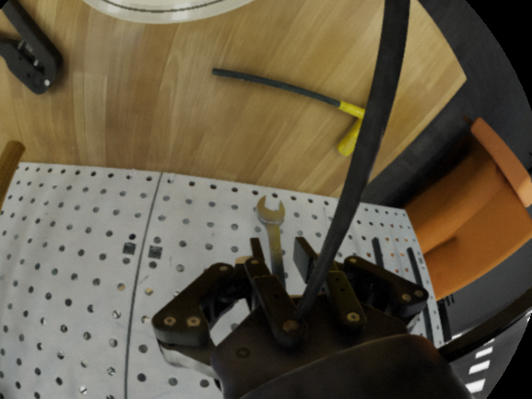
I'm teleoperating. How do I nudge the gripper in its own frame to get to the spanner at (264, 214)? Answer: Left by 0.3 inches, then up by 0.8 inches, then forward by 1.2 inches
Distance and direction, both horizontal and vertical, from the gripper's aim to the point at (60, 232)? Answer: Left by 8.5 inches, then up by 0.3 inches
Determine the axial distance between the fingertips and the point at (164, 40). Answer: ~0.2 inches
